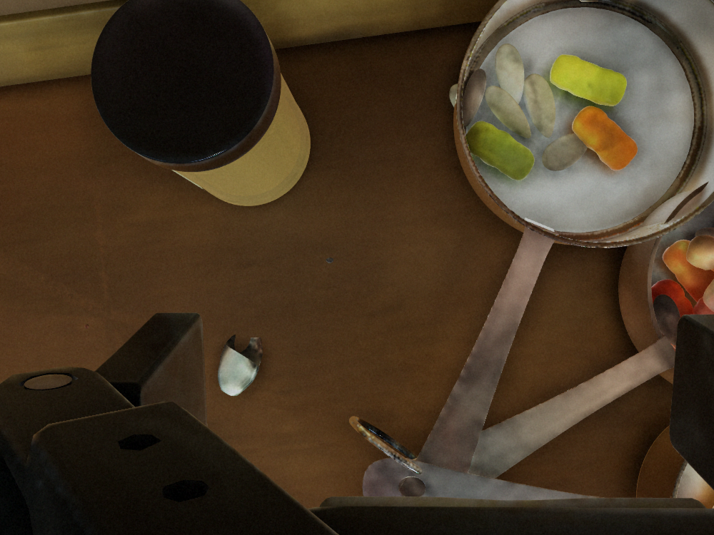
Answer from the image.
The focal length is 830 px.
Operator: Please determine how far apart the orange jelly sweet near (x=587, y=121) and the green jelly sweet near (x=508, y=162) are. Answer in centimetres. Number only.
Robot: 2.8
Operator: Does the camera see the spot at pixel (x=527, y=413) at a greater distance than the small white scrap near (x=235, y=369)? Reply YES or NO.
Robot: NO.
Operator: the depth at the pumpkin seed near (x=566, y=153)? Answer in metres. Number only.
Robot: 0.266
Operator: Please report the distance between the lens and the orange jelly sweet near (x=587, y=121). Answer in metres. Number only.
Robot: 0.261
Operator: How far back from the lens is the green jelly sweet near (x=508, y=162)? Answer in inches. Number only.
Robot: 10.4
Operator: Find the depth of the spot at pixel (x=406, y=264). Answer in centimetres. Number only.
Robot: 27.8
